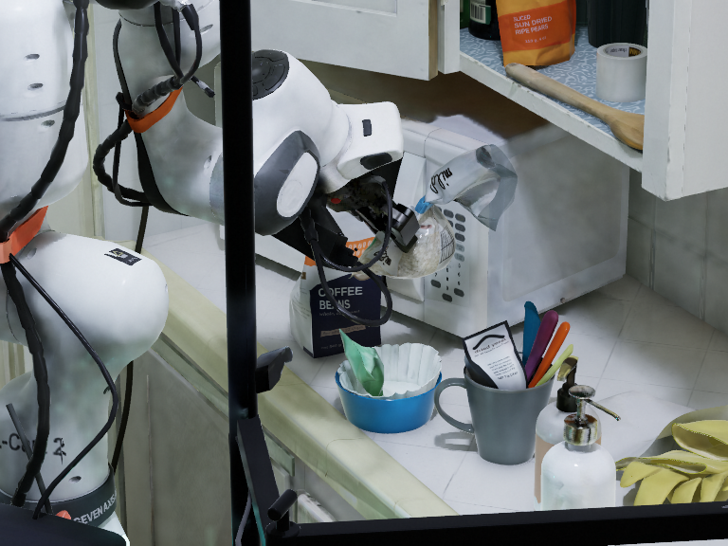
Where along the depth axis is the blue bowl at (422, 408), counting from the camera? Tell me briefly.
Looks like 2.69 meters.
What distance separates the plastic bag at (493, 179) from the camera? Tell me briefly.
Roughly 2.64 meters.
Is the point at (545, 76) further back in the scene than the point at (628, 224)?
No
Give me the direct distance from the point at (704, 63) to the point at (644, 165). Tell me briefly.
Approximately 0.13 meters.
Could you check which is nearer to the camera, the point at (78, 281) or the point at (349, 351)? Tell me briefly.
I'd say the point at (78, 281).
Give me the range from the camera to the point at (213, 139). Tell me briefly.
2.43 meters from the camera.
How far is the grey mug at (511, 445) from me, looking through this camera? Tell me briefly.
Roughly 2.61 meters from the viewpoint.
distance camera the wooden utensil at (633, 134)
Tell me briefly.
The depth is 2.51 meters.
